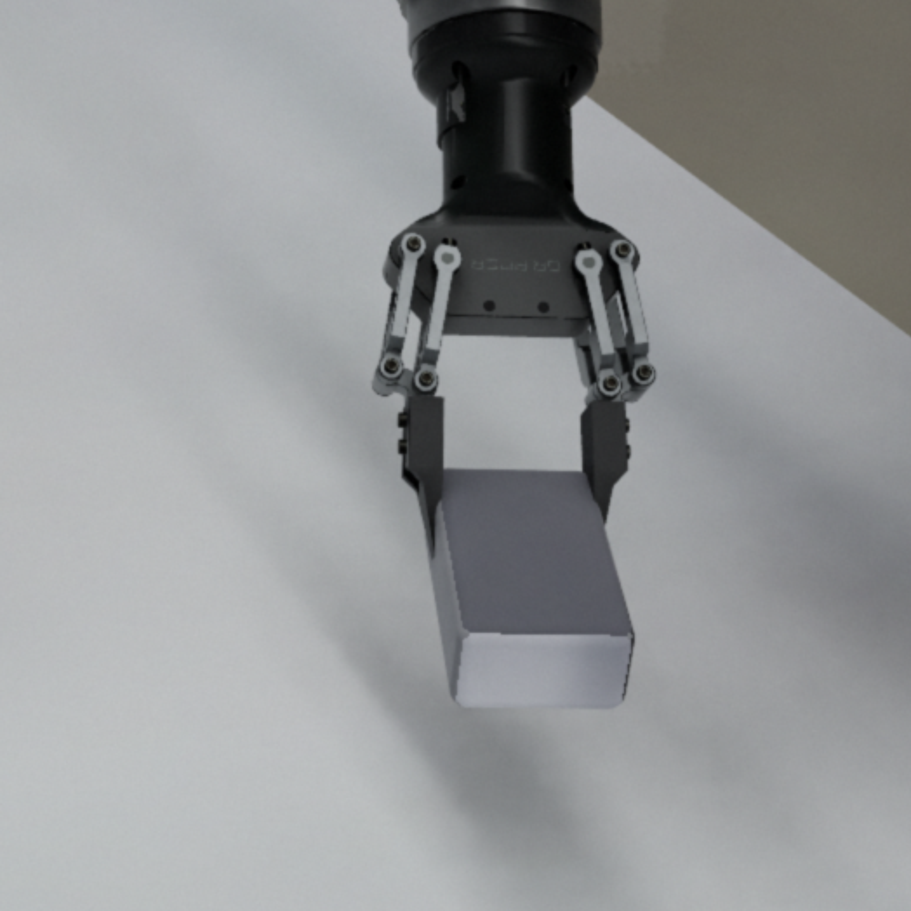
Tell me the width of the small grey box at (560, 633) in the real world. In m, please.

The real-world width of the small grey box at (560, 633) is close to 0.068 meters.

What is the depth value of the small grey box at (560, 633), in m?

The small grey box at (560, 633) lies at roughly 0.748 meters from the camera.

